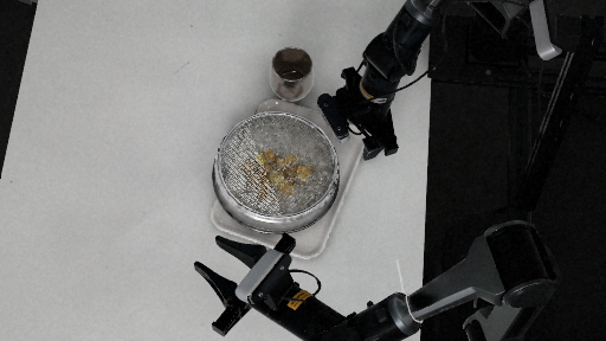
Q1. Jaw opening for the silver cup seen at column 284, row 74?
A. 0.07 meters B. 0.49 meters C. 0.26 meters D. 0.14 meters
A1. A

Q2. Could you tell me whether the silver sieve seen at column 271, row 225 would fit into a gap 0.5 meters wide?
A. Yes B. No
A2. A

